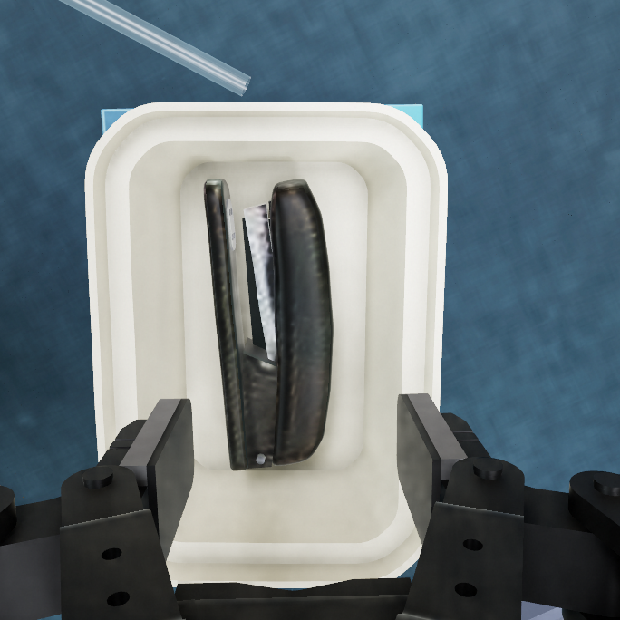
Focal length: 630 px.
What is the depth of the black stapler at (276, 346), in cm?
26.0
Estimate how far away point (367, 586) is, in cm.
8.3
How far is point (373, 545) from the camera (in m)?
0.248
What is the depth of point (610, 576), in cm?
10.0
